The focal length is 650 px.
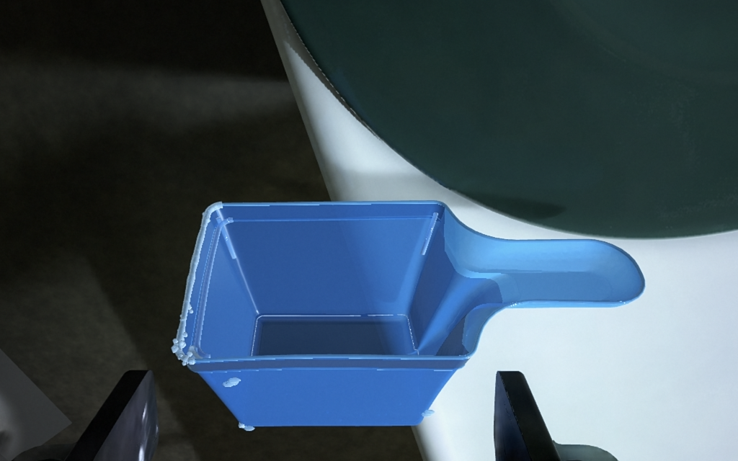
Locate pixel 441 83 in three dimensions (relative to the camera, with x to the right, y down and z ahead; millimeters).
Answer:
(19, -39, 171)

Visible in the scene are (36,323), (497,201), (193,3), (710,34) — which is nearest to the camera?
(710,34)

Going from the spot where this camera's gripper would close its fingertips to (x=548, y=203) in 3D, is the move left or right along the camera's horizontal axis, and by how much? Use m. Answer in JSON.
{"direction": "right", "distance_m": 0.065}

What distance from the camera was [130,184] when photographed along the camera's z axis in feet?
4.125

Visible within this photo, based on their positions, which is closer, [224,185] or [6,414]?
[224,185]

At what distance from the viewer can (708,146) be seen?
18.1cm

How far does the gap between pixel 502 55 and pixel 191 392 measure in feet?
5.061

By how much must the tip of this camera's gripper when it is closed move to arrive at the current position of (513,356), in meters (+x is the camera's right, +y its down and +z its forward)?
(0.064, 0.007, 0.062)

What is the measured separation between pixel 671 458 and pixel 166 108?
42.33 inches

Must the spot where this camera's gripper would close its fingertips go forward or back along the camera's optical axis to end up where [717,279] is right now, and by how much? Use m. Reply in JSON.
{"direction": "forward", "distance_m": 0.045}

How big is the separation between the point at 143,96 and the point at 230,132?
164 millimetres

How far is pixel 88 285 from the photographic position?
138.6cm

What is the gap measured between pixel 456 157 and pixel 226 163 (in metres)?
1.100

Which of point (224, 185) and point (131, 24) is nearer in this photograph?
point (131, 24)

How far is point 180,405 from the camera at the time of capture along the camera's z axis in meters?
1.594

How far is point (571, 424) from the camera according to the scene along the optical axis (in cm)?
26.2

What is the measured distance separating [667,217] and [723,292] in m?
0.049

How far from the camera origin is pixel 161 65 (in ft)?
3.719

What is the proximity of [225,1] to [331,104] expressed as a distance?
0.982 m

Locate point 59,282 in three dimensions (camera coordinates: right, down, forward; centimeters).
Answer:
(-65.7, 11.1, 138.0)

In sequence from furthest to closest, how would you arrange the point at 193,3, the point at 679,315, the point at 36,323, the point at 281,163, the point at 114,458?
the point at 36,323
the point at 281,163
the point at 193,3
the point at 679,315
the point at 114,458

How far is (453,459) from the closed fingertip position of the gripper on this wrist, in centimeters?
12.1

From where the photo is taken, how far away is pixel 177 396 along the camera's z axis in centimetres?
157.6

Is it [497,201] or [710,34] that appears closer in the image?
[710,34]

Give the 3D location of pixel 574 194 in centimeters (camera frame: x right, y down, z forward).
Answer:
(6.1, -1.1, 19.3)

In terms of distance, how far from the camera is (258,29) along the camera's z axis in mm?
1105

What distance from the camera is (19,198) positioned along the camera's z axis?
1.267 metres
